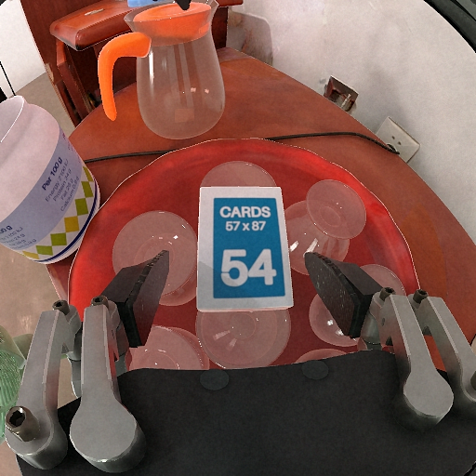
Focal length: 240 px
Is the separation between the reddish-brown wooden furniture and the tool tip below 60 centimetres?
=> Yep
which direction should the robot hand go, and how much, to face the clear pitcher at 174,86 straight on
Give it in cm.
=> Left: 6 centimetres; up: 14 centimetres
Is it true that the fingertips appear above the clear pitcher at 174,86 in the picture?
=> Nope
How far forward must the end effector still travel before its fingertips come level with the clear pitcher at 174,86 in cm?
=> 15 centimetres
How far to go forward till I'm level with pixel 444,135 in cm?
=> 18 centimetres
